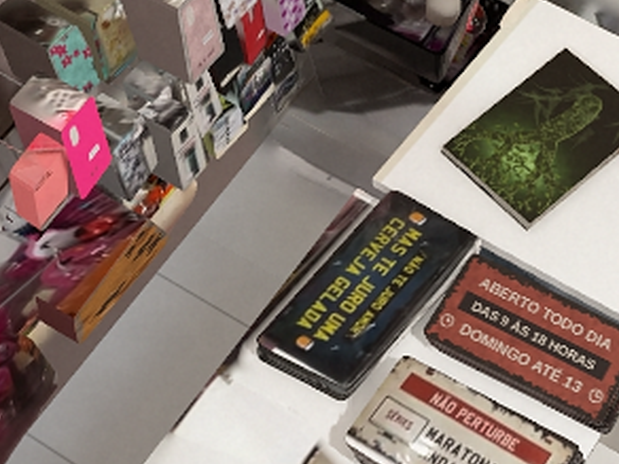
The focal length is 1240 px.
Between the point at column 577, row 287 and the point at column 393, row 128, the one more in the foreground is the point at column 577, row 287.
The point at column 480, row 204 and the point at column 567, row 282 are 0.19 m apart.
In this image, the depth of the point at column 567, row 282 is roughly 1.90 m.
